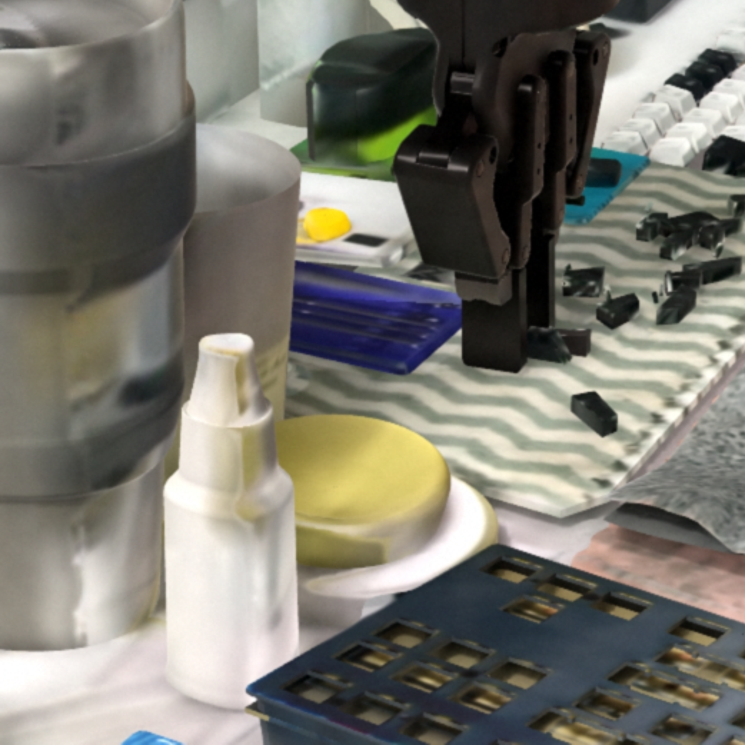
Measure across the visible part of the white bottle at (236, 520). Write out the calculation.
Physical span ~ 3.6 cm
Edges: (164, 522), (294, 520)
Apparent span = sqrt((294 - 164)**2 + (522 - 520)**2) = 130 px
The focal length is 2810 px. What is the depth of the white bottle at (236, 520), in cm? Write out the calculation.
Distance = focal length * physical span / apparent span = 2810 * 3.6 / 130 = 77.8 cm
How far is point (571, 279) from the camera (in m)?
1.02
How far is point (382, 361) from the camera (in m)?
0.96
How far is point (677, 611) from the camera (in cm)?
81.0
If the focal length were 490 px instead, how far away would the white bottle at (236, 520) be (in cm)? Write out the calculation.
Distance = focal length * physical span / apparent span = 490 * 3.6 / 130 = 13.6 cm
